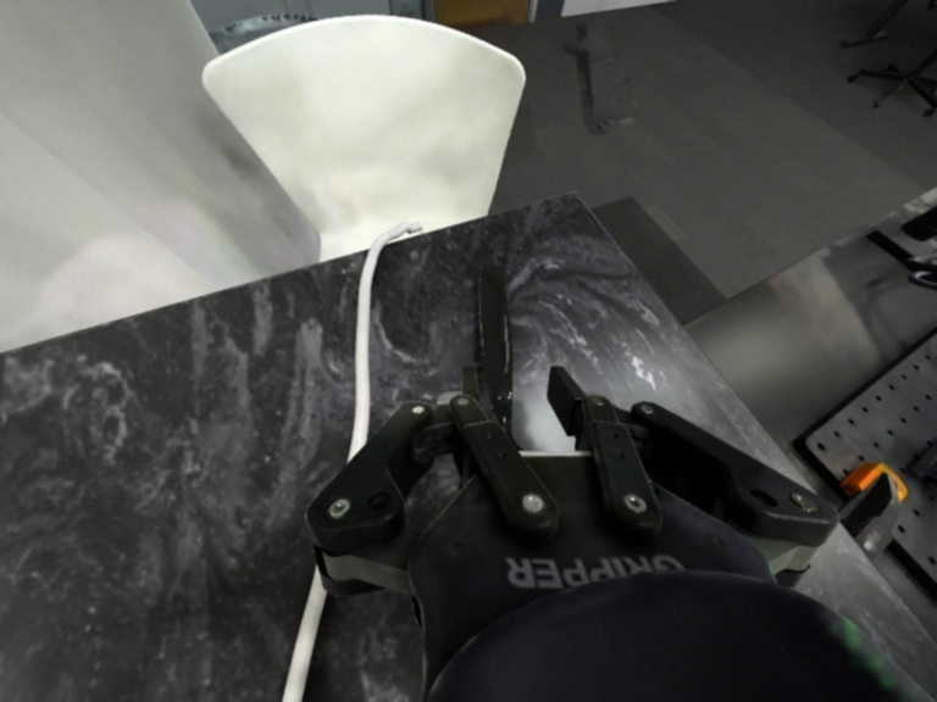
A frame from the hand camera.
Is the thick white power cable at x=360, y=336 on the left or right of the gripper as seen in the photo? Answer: left
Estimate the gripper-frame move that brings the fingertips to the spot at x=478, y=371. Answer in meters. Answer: 0.016 meters to the left, 0.015 meters down, 0.043 meters forward
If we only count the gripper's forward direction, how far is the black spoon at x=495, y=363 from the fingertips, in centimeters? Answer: 2.7 centimeters
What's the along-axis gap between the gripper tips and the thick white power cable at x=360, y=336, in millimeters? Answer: 36 millimeters
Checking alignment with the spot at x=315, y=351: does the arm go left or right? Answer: left
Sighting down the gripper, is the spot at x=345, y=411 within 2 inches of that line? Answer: no
